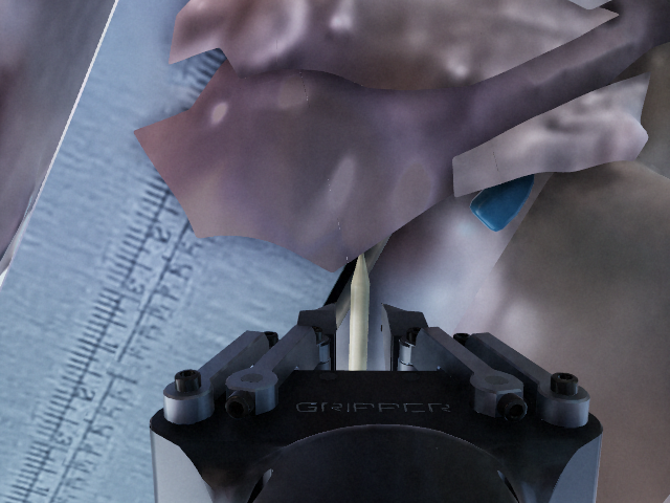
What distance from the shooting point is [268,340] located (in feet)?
0.523

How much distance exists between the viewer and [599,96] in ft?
0.685

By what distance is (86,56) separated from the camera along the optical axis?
1.936 feet

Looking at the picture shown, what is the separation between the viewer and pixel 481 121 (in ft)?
0.696

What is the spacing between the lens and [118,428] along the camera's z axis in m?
0.243

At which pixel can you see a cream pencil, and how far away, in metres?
[356,294], 0.229 metres

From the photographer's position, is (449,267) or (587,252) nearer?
(587,252)

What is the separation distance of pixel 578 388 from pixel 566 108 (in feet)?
0.414

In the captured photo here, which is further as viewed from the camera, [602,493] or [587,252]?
[587,252]

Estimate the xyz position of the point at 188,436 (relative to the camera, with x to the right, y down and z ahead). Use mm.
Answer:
(-28, 36, 112)

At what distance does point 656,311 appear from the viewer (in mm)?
161

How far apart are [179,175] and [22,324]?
0.087 m

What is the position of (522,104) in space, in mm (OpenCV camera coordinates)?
(70, -54, 213)

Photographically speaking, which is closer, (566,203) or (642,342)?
(642,342)

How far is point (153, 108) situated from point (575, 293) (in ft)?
0.523

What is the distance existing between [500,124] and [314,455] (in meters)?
0.163

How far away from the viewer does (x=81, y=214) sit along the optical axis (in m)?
0.211

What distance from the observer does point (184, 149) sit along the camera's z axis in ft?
0.663
